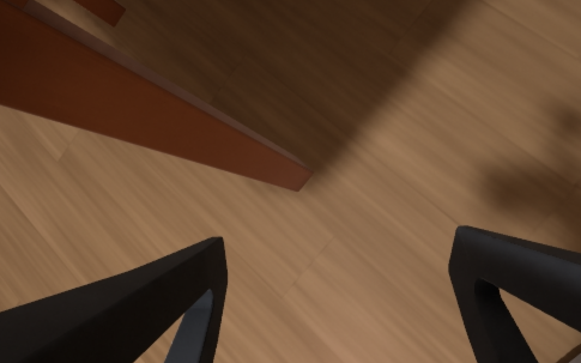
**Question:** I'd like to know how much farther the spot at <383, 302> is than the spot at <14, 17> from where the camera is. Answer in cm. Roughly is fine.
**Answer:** 52 cm.

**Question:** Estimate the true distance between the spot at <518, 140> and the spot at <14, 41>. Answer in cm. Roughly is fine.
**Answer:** 77 cm.

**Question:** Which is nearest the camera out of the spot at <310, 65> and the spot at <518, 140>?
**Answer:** The spot at <518, 140>.

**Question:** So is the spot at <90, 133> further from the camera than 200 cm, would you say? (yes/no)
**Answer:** No.

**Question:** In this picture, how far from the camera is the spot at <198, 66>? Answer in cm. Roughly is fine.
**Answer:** 96 cm.

